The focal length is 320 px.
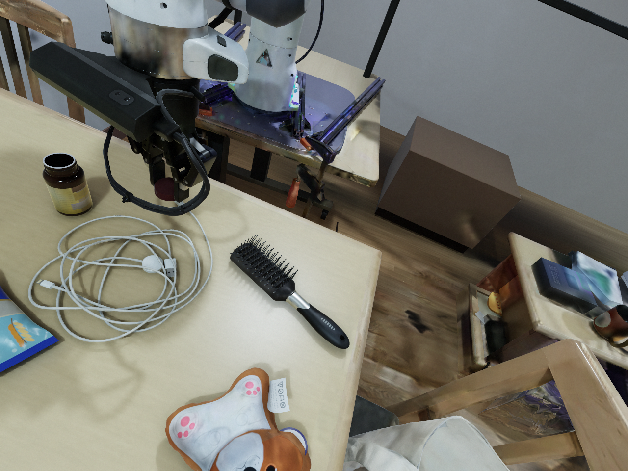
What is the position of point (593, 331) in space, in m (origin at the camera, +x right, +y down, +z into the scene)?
(0.984, 0.337, 1.123)

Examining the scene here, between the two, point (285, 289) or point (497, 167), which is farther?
point (497, 167)

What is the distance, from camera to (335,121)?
857mm

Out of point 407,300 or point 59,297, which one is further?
point 407,300

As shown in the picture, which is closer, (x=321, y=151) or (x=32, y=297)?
(x=32, y=297)

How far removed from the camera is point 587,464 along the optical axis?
1.26 meters

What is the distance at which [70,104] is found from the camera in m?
0.79

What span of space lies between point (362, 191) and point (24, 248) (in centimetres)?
184.6

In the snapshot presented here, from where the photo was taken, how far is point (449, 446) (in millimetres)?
441

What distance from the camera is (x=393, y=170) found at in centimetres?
193.4

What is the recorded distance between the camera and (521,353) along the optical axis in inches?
47.05

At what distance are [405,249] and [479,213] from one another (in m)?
0.43

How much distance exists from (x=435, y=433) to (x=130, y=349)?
41.7 centimetres

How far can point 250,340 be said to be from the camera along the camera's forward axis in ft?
1.40

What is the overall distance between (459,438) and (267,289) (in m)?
0.33

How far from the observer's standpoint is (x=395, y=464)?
0.35 m

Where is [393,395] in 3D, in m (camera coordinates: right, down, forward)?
(0.307, 0.617, 1.230)
